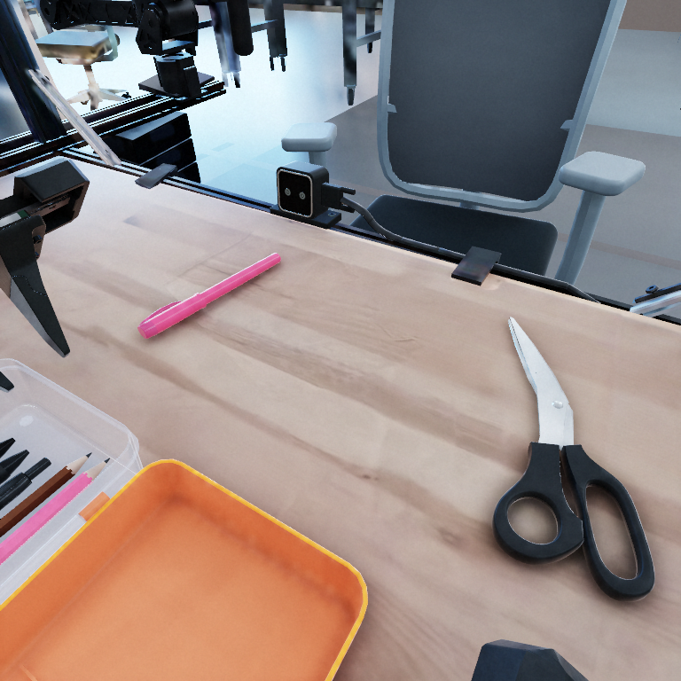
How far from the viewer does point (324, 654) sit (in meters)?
0.197

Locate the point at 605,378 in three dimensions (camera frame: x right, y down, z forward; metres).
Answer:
(0.176, 0.025, 0.310)

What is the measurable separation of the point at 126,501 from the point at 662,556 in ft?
0.858

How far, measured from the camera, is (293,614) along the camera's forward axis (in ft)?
0.685

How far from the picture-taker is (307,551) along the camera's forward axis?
8.30 inches

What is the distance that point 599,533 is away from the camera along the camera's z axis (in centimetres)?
23.3

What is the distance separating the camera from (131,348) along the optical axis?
1.146ft

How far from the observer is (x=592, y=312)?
1.184 ft

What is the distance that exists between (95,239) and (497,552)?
45.6 centimetres

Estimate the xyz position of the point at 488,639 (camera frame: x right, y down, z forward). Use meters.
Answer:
(0.063, 0.129, 0.201)

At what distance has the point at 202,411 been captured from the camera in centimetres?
30.1

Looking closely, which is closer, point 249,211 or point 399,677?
point 399,677

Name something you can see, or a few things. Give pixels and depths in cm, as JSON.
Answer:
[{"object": "pink highlighter", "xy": [166, 321], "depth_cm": 35.5}, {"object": "black handled scissors", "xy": [547, 480], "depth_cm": 24.6}, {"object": "brown pencil", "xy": [18, 512], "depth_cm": 24.2}]

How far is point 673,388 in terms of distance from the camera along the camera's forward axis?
30.1cm

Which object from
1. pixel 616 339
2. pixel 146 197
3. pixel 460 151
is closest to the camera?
pixel 616 339

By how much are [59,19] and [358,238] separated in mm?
774

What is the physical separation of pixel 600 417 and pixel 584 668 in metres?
0.142

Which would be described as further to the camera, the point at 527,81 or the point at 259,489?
the point at 527,81
